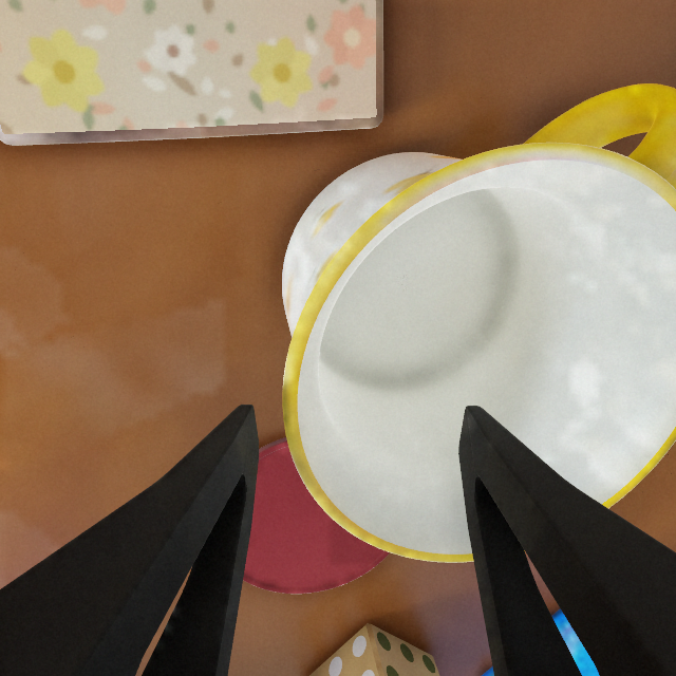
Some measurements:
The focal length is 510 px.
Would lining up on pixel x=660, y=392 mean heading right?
yes
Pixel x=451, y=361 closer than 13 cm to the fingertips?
yes
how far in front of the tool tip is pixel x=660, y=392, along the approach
1.9 cm.
